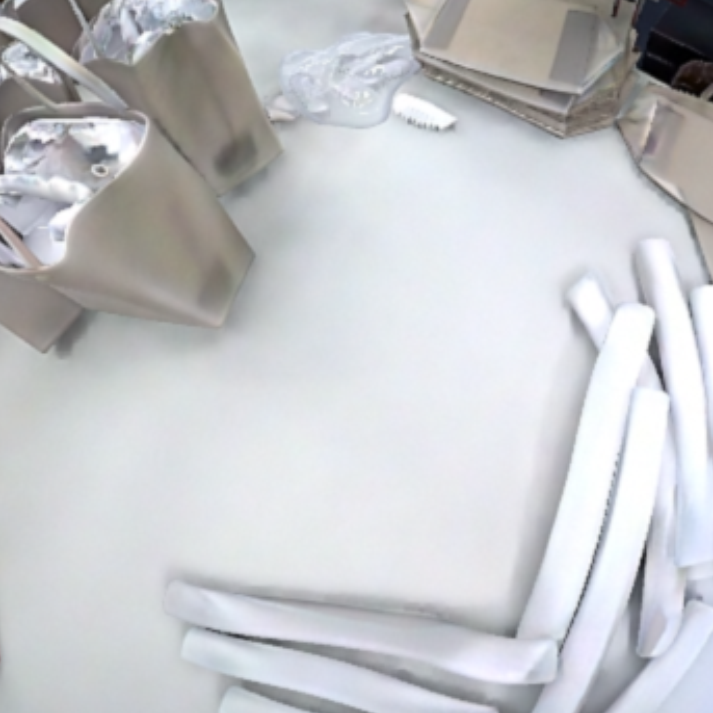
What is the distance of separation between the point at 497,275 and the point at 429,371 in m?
0.158

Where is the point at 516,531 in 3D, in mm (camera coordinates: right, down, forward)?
(185, 203, 500)

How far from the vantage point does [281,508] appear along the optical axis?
554mm

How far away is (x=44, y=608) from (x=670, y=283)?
978 mm

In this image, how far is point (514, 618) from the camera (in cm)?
46.7

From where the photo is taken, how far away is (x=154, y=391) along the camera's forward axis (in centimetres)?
63.2

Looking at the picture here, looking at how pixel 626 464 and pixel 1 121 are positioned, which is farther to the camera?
pixel 1 121

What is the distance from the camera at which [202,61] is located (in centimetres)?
50.8

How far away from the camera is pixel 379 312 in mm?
615

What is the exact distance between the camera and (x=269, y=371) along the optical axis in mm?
615

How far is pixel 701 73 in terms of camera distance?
82.9cm

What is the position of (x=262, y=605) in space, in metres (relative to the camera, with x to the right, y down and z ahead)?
(-0.095, 0.291, 0.489)

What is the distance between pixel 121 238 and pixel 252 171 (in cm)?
33.9

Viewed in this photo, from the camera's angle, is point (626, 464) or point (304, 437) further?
point (304, 437)

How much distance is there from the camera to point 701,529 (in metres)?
0.393

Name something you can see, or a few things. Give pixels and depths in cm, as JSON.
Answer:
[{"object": "upright stuffed beige tote", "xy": [61, 186], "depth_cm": 39.6}, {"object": "folded beige tote", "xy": [547, 46], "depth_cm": 55.5}]

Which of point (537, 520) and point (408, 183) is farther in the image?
point (408, 183)

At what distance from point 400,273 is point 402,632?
1.460 ft
